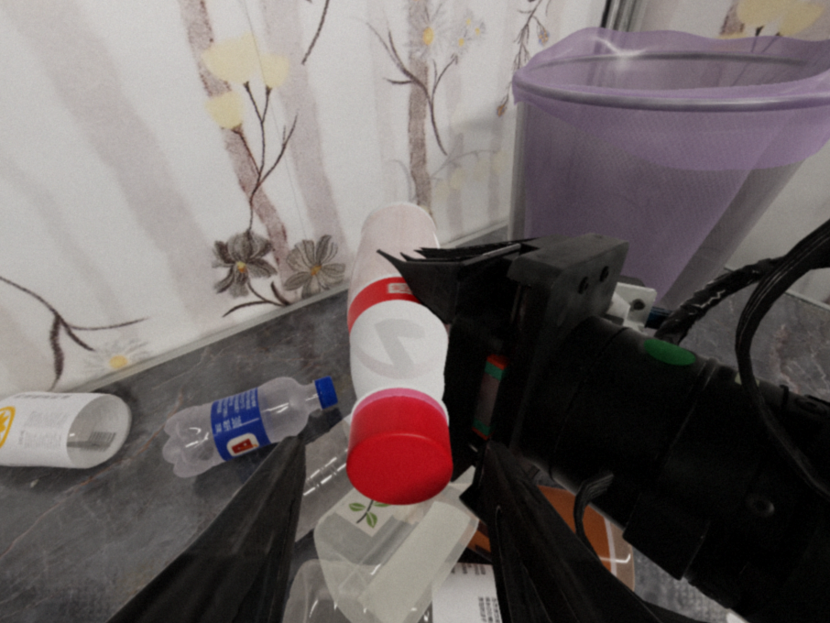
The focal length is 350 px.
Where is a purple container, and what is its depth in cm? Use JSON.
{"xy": [679, 85], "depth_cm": 38.8}
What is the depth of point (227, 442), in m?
0.313
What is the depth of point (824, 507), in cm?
6.9
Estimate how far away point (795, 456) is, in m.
0.067
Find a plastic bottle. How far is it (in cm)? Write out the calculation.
Location: (276, 412)
Opposite edges: (229, 396), (251, 450)
Size in pixels = √((251 − 229)² + (450 − 396)²) = 58 px
Physical size ≈ 5.4 cm
Distance from the camera = focal length × physical size ÷ size in pixels = 350 × 5.4 ÷ 58 = 32.6 cm
